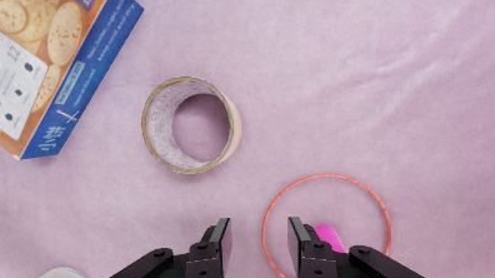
Left or right of the claw is the point at (449, 242)? right
By how much should the gripper move forward to bring its tips level with the point at (449, 242), in inches? Leave out the unit. 4.6
